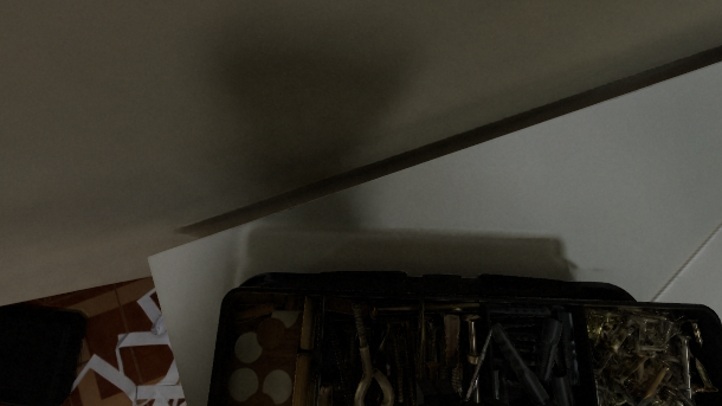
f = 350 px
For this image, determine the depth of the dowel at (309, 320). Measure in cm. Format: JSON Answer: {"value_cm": 20.8}
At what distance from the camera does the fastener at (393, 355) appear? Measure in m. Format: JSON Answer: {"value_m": 0.205}
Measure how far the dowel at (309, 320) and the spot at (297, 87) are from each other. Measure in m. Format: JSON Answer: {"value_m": 0.133}
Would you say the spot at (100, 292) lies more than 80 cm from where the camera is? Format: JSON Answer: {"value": true}
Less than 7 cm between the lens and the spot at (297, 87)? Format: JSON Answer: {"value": false}
